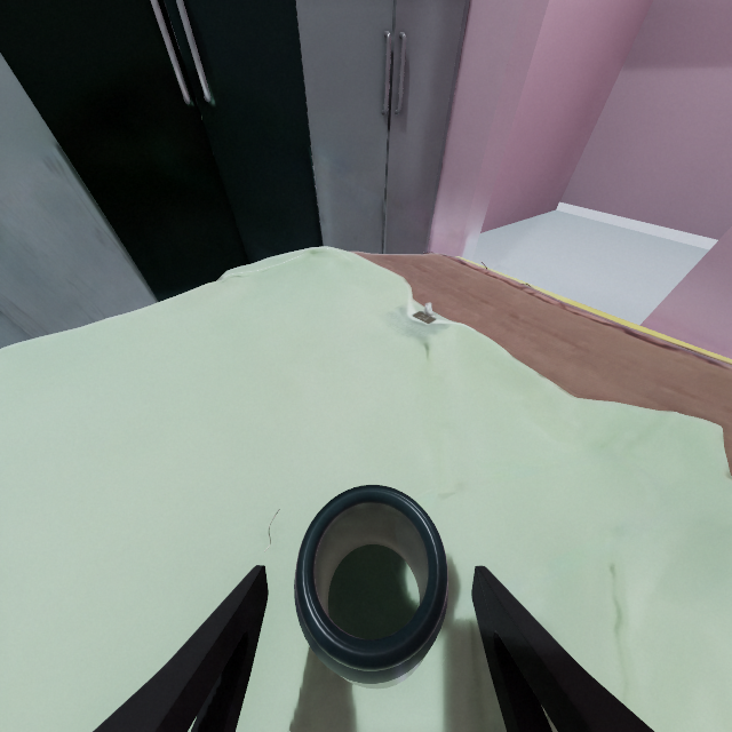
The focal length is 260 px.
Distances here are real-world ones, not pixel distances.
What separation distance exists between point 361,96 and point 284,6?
0.261 metres

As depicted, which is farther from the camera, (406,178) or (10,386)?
(406,178)

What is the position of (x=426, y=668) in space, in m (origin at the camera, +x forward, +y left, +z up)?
(0.111, -0.025, -0.127)

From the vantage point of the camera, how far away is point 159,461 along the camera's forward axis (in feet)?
0.566

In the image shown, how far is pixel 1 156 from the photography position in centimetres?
51.7

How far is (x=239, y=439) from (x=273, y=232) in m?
0.876

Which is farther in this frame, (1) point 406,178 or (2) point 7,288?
(1) point 406,178

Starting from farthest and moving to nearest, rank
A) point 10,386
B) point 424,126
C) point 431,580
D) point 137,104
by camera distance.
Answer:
point 424,126, point 137,104, point 10,386, point 431,580

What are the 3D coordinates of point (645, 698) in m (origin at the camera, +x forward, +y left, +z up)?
(0.098, -0.103, -0.123)

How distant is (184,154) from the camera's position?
661 millimetres

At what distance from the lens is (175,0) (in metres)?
0.517

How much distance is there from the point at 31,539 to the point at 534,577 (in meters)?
0.264

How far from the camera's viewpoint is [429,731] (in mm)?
100

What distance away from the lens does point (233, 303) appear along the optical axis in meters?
0.303

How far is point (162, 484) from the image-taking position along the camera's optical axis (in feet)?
0.533

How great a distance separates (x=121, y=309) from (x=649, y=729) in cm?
107.2

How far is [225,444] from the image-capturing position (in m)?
0.181

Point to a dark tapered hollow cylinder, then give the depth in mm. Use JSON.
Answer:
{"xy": [366, 665], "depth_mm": 41}
